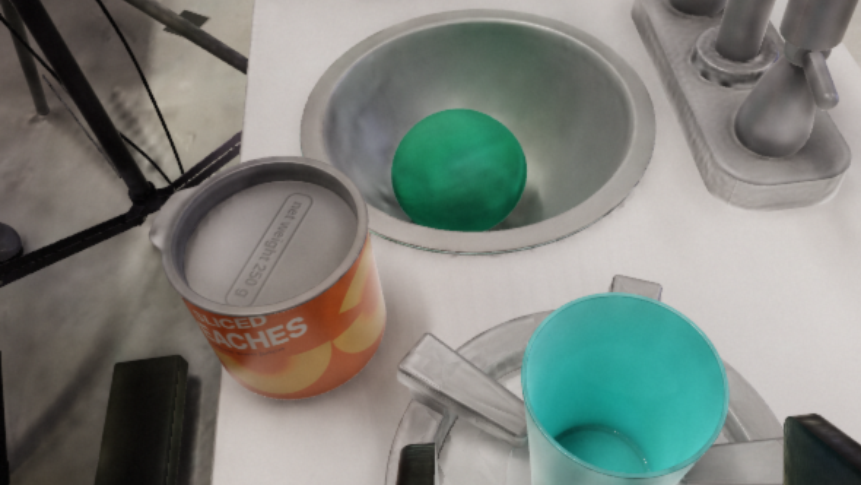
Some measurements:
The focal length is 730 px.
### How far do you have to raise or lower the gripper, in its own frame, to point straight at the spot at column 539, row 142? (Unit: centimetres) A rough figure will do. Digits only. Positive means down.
-7

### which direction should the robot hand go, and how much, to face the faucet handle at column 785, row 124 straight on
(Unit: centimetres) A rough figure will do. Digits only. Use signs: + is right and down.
[10, -7]

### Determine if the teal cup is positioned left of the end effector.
no

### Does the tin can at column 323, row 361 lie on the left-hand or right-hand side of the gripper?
left

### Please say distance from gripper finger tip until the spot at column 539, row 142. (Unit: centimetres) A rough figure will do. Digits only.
26

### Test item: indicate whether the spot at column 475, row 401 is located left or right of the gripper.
left

